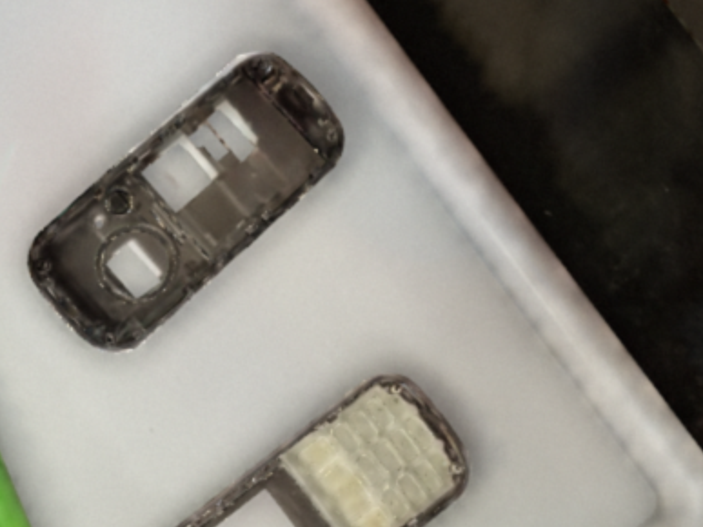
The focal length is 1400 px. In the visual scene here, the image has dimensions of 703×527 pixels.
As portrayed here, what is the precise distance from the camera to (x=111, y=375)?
422 mm

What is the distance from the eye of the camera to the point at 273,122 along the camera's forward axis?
430 mm

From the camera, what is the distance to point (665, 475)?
0.428m

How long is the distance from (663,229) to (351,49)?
114 mm

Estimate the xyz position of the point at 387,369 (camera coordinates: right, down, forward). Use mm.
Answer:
(11, 33, 430)

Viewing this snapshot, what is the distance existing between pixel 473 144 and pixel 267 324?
83 millimetres

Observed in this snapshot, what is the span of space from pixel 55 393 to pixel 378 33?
146 mm

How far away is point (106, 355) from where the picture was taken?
42.3cm

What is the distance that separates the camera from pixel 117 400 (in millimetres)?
422

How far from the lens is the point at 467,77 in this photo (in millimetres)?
443

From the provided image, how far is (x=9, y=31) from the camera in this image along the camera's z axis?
42.7 cm

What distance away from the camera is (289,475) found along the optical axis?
421 mm

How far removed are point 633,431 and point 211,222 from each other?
143 millimetres

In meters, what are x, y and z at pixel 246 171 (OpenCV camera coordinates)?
(-0.032, -0.028, 0.428)
